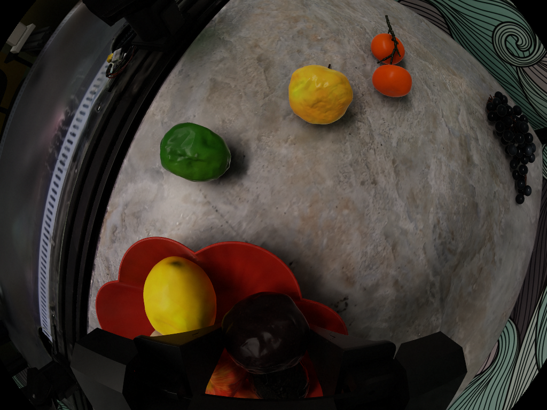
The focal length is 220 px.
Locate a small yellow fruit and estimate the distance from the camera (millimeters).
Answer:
(329,100), 155 millimeters

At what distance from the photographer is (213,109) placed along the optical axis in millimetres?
203

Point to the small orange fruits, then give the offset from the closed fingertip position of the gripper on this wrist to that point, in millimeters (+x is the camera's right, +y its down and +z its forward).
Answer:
[392, 75], offset (120, -220, 16)

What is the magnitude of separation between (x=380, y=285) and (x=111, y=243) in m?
0.306

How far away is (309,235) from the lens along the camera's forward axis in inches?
7.92

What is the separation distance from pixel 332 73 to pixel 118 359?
221 mm

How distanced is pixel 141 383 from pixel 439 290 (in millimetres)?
305

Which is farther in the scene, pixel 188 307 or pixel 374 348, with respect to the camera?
pixel 188 307

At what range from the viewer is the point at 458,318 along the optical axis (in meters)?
0.199

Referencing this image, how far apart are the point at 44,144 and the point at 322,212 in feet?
1.430

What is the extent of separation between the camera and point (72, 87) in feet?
0.660

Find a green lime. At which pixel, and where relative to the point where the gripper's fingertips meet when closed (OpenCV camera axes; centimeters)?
(187, 150), offset (-6.3, -13.6, 0.9)

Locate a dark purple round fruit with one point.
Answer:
(250,333)

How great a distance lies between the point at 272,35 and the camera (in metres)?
0.203

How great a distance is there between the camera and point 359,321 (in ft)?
0.656

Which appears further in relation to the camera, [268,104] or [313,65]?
[268,104]

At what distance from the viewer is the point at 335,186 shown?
0.201m

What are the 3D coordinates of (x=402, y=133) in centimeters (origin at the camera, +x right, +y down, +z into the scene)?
(14.4, -8.0, 20.2)

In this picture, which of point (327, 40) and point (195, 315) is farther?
point (327, 40)

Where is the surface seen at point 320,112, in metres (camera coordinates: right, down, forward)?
(0.040, -0.078, 0.168)

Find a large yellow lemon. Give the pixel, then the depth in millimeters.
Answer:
[177, 310], 131 millimeters

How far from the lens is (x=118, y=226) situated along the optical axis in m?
0.202
